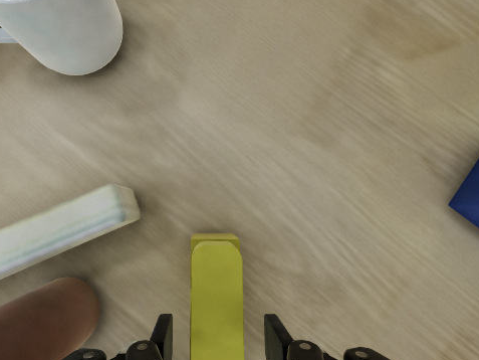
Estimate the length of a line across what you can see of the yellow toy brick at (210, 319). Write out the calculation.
Real size ≈ 2.9 cm
Endpoints: (190, 319), (244, 319)
Apparent size = 244 − 190 = 54 px
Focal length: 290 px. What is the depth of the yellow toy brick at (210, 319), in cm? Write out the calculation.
Depth = focal length × real size ÷ apparent size = 290 × 2.9 ÷ 54 = 15.6 cm
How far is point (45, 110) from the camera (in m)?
0.23
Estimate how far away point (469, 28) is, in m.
0.24
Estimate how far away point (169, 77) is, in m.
0.24
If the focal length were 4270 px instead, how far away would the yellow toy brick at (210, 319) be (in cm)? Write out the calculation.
Depth = focal length × real size ÷ apparent size = 4270 × 2.9 ÷ 54 = 229.3 cm
